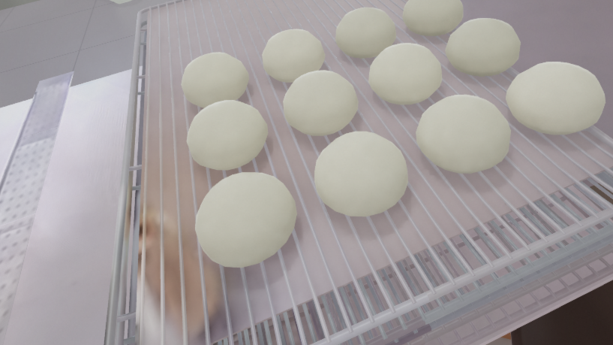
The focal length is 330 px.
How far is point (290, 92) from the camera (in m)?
0.30
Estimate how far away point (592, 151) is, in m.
0.27
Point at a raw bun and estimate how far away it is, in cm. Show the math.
Location: (551, 107)
Opposite edges: (555, 61), (555, 134)
Span in pixels = 134 − 61 = 73 px
Real span ≈ 6.2 cm
Depth = focal length × real span / span in pixels = 330 × 6.2 / 73 = 28.0 cm
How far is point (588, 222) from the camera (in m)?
0.22
